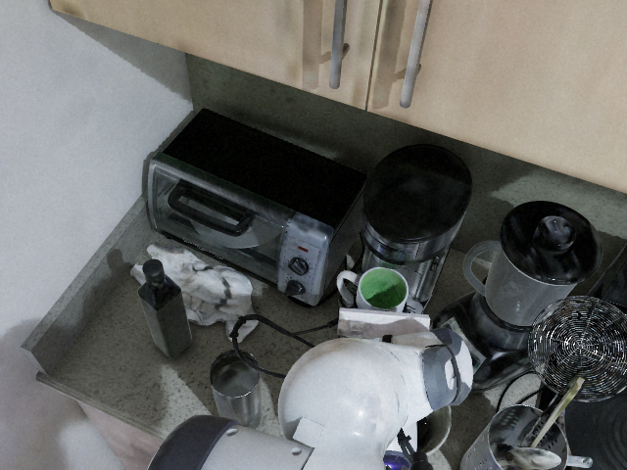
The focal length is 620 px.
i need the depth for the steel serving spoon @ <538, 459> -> approx. 35 inches
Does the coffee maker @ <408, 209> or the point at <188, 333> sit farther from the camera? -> the point at <188, 333>
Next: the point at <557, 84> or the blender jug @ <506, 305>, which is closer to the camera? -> the point at <557, 84>
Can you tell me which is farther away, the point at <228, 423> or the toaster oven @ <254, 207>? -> the toaster oven @ <254, 207>
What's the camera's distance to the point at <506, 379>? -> approx. 45 inches
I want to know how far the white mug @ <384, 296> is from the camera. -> approx. 45 inches
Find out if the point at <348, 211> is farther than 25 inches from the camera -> yes
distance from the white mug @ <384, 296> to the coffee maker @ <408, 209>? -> approx. 8 inches
